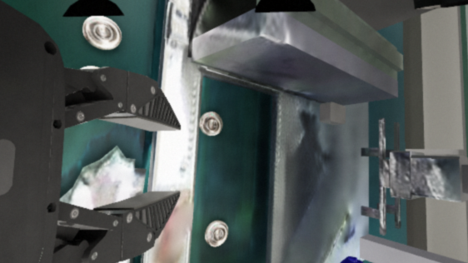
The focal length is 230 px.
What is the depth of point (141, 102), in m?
0.143
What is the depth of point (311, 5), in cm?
2.2
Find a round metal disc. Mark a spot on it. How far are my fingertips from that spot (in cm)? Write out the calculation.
Where the fingertips would meet: at (166, 160), depth ≈ 20.2 cm
Round metal disc: at (215, 236), depth ≈ 33.2 cm
Ahead = object depth - fingertip depth = 33.2 - 20.2 = 13.0 cm
Right of the fingertips ≈ 1.8 cm
Down from the fingertips ≈ 12.6 cm
Distance = √(ahead² + right² + down²) = √(13.0² + 1.8² + 12.6²) = 18.2 cm
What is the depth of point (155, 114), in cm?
16.1
